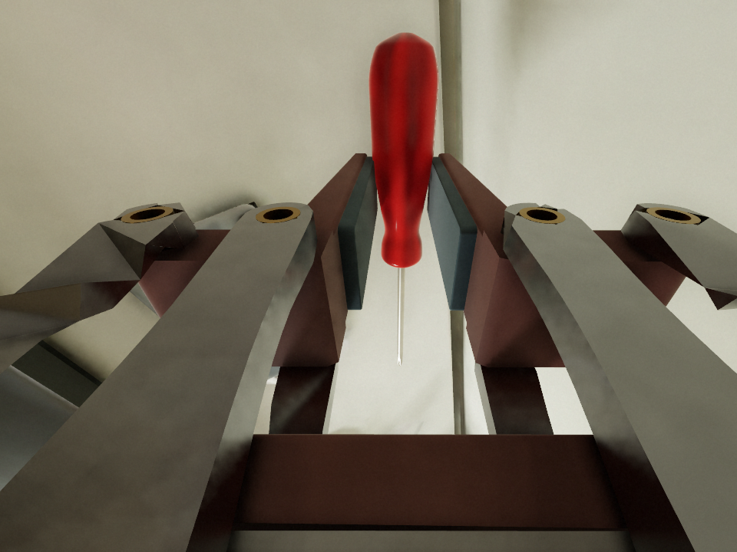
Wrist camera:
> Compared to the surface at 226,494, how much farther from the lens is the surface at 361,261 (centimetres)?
approx. 4.6 centimetres
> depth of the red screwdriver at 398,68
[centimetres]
approx. 7.4 centimetres
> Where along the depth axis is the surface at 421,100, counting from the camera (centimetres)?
approx. 7.8 centimetres
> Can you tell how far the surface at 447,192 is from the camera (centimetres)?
approx. 6.5 centimetres
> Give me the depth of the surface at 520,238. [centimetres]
approx. 3.3 centimetres
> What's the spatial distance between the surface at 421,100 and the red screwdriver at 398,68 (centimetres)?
approx. 1.0 centimetres
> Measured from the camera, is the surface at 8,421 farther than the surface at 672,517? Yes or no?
yes
